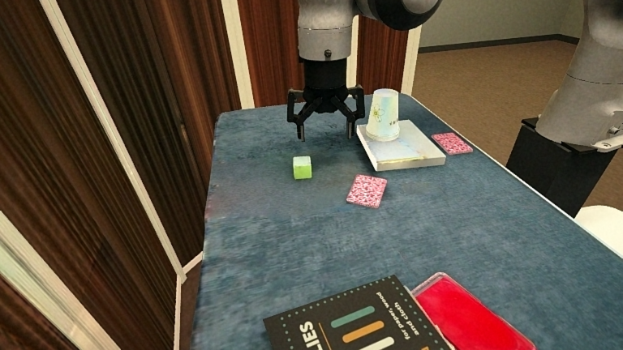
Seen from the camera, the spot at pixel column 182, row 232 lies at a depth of 123.1 cm.
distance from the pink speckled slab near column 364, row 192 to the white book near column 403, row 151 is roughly 15.7 cm
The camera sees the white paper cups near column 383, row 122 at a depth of 68.2 cm.
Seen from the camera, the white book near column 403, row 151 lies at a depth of 66.6 cm.
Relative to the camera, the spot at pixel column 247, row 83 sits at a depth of 127.1 cm.
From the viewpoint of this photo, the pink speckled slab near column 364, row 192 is 58.1 cm away.
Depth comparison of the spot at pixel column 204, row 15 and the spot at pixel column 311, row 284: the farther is the spot at pixel column 204, row 15.
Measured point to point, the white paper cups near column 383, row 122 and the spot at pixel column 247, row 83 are 77.7 cm apart.
